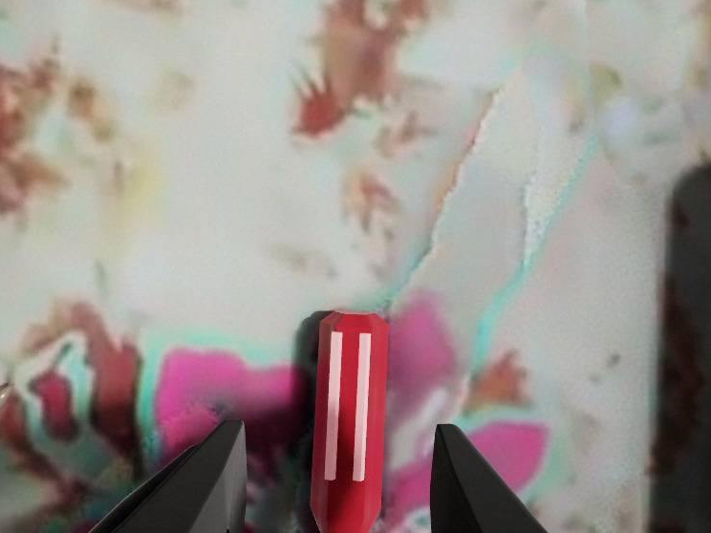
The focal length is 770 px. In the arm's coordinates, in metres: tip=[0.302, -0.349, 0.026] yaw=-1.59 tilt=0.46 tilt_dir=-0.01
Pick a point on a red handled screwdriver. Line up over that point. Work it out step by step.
Red handled screwdriver: pixel (361, 363)
Where the gripper would land: (342, 415)
Error right in the image ~ 0.003 m
Error up in the image ~ 0.009 m
Image right, in the arm's axes = (cos(yaw), sin(yaw)) = (cos(-1.59), sin(-1.59)) = (-0.019, -1.000)
Image up, in the arm's axes = (-sin(yaw), cos(yaw)) = (1.000, -0.019)
Move = error right * image right + error up * image up = 0.003 * (-0.019, -1.000) + 0.009 * (1.000, -0.019) = (0.009, -0.003) m
New position = tip + move = (0.302, -0.349) + (0.009, -0.003) = (0.311, -0.352) m
Distance to move = sqrt(0.009**2 + (-0.003)**2) = 0.009 m
Lined up to begin with (within 0.02 m)? 0.009 < 0.02, so yes
